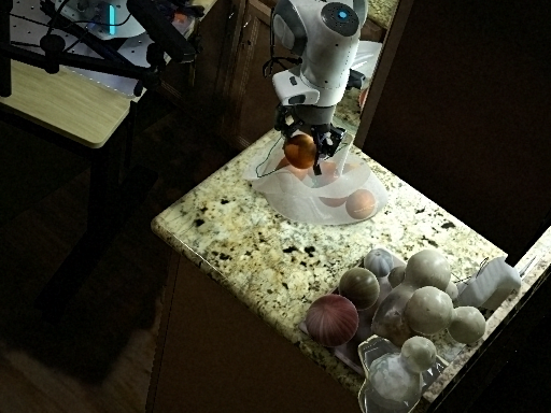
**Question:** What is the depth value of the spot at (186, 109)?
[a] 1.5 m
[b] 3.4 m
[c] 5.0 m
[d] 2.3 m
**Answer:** b

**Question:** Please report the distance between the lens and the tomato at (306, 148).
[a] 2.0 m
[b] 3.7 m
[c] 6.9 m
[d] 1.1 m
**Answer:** a

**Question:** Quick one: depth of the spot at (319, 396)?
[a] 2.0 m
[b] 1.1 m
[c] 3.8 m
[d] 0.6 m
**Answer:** a

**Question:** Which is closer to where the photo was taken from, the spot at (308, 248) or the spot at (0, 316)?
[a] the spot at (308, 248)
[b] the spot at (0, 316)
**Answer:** a

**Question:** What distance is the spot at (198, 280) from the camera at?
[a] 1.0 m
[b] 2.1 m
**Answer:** b

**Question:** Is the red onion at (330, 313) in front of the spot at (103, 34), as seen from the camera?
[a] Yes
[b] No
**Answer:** a

